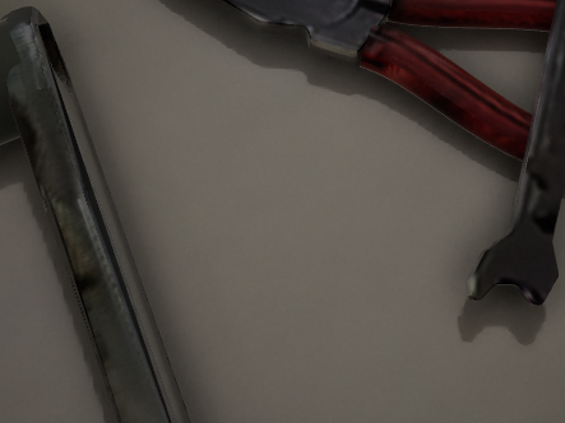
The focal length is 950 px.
### Compute the depth of the point at [406, 89] in camera coordinates. In centimeters, please.
26.0cm or so.

### I need to know: is the grey spanner at [528, 232] over 16cm from the camera? Write 1 for yes and 0 for no.
1

### What's the depth to the point at [77, 291] in centimeters?
I'd estimate 23.2cm.

### Camera distance of the point at [523, 212] in centimeters?
The camera is 24.2cm from the point at [523, 212].

### What's the distance from my viewpoint to the point at [55, 167] in centimeters?
Somewhere near 23.6cm.

### Camera distance of the point at [373, 45] in centimeters?
Maybe 25.3cm.

### How far is the grey spanner at [528, 232] away from the point at [523, 212] in centimeters?
My estimate is 0.5cm.

### Work out how much farther the point at [263, 29] lies from the camera than the point at [167, 404] does. In centimeters, please.
About 3.4cm.

